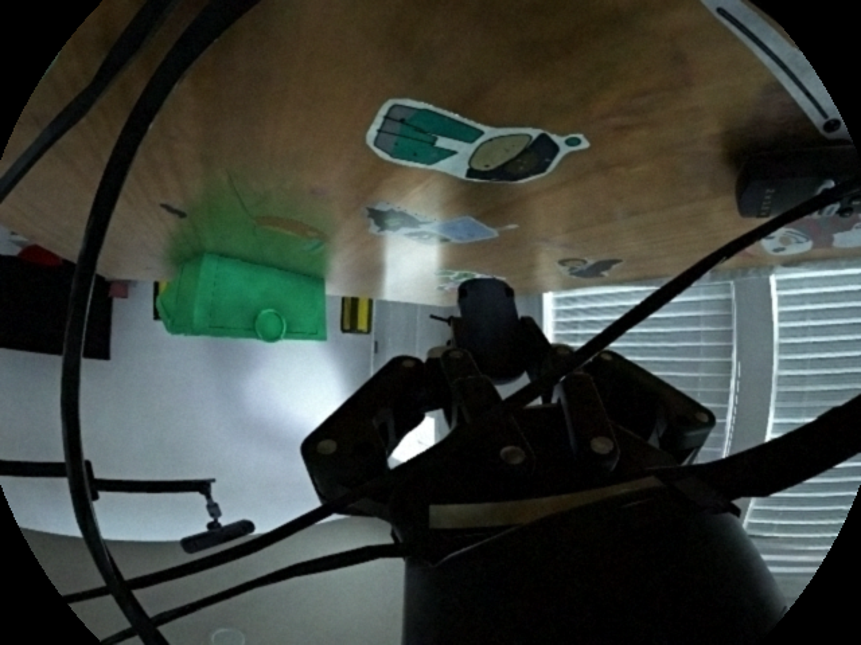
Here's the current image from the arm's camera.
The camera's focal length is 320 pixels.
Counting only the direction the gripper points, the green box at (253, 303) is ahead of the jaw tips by 6.2 cm.
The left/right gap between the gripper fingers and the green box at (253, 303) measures 17.4 cm left.
